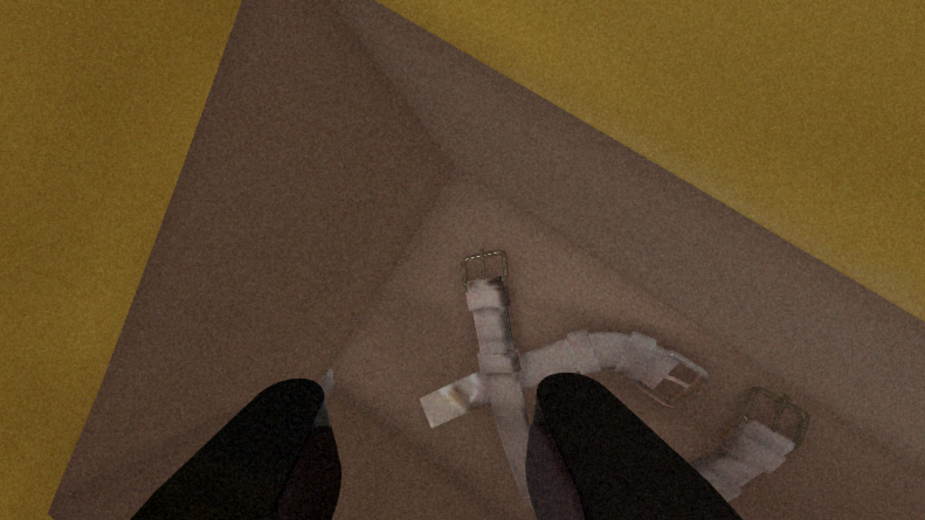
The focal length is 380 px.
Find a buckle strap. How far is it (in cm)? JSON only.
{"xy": [499, 359], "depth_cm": 21.0}
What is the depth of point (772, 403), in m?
0.184
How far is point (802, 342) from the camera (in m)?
0.095
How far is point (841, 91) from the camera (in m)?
0.023
